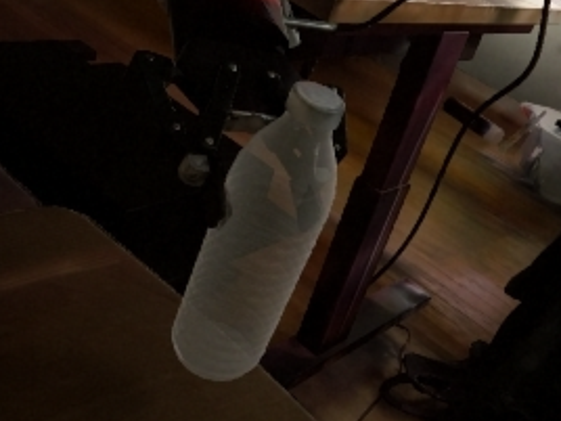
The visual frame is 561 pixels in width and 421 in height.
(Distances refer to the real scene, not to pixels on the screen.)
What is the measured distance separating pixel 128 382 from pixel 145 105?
214 millimetres

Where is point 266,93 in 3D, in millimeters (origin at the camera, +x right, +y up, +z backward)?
(-7, 73, -449)

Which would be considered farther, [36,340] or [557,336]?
[557,336]

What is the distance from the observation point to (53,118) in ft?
4.470

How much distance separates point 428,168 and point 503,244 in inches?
16.07

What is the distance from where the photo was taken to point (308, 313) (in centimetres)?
113.8

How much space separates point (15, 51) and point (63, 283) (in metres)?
1.299

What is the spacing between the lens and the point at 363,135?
231.7 centimetres

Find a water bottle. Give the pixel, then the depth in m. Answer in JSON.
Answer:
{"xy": [266, 195], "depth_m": 0.373}

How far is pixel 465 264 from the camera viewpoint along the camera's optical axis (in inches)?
70.27

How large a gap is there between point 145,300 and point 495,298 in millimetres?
1247

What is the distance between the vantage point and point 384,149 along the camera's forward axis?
97.9 centimetres

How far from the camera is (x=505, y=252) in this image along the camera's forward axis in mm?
1908

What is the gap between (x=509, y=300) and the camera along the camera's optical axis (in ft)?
5.564

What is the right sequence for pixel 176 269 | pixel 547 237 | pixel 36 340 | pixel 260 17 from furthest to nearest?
pixel 547 237 > pixel 176 269 > pixel 36 340 > pixel 260 17

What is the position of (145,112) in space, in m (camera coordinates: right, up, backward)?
(-0.073, 0.055, -0.412)

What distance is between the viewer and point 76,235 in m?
0.684

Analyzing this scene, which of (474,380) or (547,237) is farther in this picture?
(547,237)
